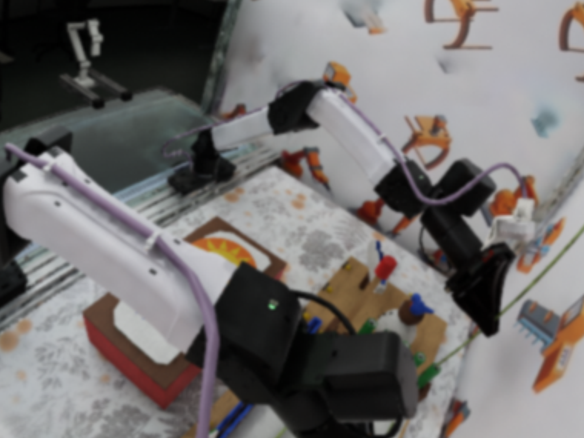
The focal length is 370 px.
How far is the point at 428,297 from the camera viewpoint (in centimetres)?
86.5

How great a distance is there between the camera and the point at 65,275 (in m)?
0.602

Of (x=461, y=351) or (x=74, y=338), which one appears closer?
(x=74, y=338)

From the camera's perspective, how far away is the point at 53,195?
8.80 inches

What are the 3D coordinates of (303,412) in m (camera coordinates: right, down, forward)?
(0.008, 0.153, 0.265)

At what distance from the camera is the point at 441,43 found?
0.784 m

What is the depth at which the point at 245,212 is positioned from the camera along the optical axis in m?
0.892

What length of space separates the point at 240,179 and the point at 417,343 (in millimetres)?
641

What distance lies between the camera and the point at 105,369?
493 millimetres

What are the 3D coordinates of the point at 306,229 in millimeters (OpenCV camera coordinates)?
(36, 27, 918)

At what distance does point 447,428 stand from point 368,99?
32.20 inches

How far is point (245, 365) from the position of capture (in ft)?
0.730

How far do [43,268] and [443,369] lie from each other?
836 mm

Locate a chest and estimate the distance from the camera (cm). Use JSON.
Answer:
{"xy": [143, 374], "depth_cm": 44.3}

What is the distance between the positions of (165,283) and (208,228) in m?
0.466

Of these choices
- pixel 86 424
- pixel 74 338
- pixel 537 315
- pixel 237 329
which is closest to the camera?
pixel 237 329

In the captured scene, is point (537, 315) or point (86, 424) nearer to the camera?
point (86, 424)

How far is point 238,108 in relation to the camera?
3.873 ft
